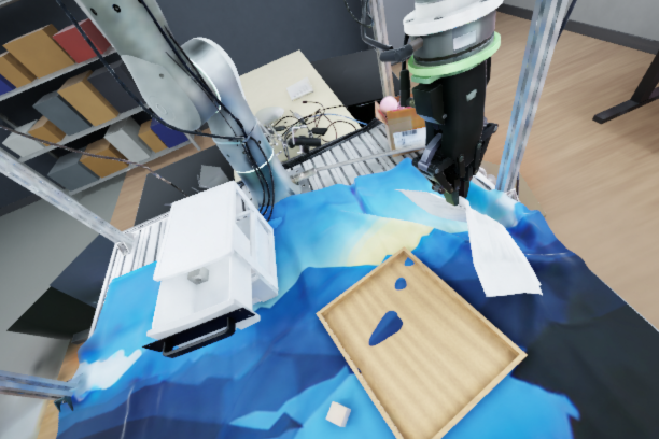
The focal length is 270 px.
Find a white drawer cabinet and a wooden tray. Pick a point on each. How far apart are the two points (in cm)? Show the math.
White drawer cabinet: pixel (193, 321), depth ≈ 46.4 cm
Wooden tray: pixel (439, 357), depth ≈ 50.5 cm
Gap across the image ≈ 44.9 cm
Depth gap = 50.5 - 46.4 = 4.1 cm
Distance = sqrt(gap across the image^2 + depth gap^2) = sqrt(44.9^2 + 4.1^2) = 45.1 cm
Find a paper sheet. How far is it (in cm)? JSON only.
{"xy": [514, 270], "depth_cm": 46.9}
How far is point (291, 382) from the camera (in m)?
0.550
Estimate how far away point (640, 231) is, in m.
1.310
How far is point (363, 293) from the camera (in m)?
0.619
